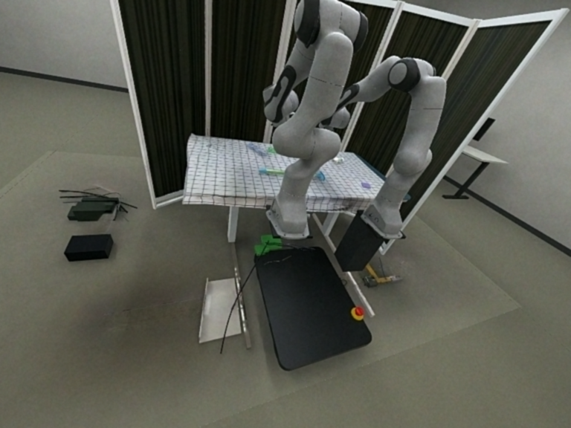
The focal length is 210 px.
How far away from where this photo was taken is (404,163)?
80.6 centimetres

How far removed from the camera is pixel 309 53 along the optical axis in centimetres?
70.4

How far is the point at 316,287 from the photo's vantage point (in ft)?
4.40

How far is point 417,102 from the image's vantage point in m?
0.78

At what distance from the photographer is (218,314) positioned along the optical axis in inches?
47.43

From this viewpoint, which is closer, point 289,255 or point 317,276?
point 317,276

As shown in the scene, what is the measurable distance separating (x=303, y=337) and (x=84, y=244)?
1433 mm

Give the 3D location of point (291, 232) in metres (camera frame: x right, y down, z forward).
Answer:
(0.022, 0.076, 0.825)

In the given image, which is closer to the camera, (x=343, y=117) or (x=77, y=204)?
(x=343, y=117)

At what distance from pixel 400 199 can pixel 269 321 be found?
0.91 metres

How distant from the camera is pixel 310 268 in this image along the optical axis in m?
1.46

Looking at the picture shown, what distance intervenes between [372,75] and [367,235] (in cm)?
73.8

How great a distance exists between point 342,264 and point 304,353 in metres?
0.51

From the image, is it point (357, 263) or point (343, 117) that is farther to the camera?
point (357, 263)

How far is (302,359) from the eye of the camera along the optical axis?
3.297 feet

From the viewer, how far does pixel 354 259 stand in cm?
117.6

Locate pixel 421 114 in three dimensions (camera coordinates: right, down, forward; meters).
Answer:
(0.517, -0.376, 0.782)
